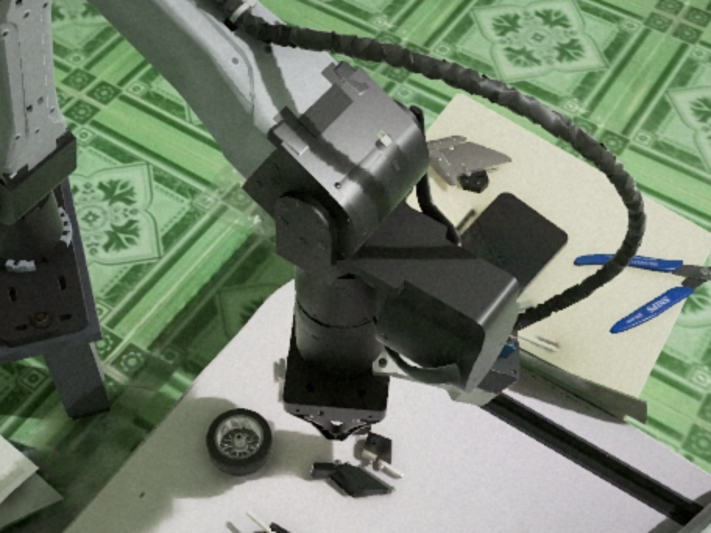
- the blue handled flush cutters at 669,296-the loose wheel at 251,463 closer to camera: loose wheel
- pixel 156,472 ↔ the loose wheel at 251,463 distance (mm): 75
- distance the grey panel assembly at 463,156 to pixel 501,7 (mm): 590
